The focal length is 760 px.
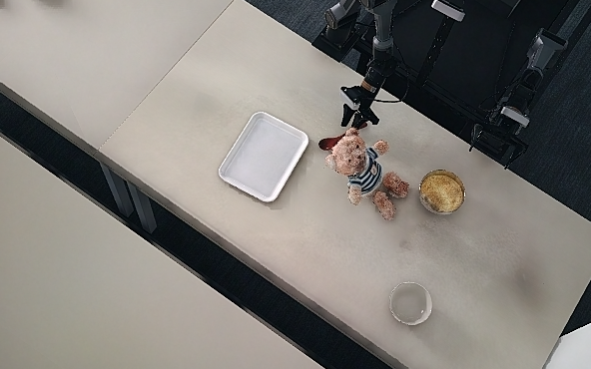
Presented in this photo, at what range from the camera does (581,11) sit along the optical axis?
11.601 ft

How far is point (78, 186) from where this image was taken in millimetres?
2964

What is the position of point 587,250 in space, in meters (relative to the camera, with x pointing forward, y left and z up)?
(2.291, -0.878, -0.200)

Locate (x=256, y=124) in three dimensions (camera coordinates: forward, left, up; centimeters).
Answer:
(236.2, 12.2, 18.7)

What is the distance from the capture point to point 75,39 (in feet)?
7.971

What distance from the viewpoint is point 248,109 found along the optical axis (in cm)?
238.3

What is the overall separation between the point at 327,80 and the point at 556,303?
97.2 centimetres

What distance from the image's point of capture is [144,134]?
232.6cm

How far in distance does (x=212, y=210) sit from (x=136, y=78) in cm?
50.3

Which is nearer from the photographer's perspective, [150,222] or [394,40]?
[394,40]

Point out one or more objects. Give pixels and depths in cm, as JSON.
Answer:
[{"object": "yellow grain", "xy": [448, 190], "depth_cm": 227.7}, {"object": "white bowl", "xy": [405, 305], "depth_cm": 217.9}, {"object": "white tray", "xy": [265, 137], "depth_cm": 234.8}, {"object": "brown teddy bear", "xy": [351, 147], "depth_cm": 216.3}]

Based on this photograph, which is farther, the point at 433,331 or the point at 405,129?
the point at 405,129

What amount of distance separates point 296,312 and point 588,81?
168.2 centimetres

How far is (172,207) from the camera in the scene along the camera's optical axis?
7.365ft

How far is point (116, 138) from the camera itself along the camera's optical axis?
7.591 ft

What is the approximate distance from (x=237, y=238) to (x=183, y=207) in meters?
0.185

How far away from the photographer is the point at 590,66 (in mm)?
3428
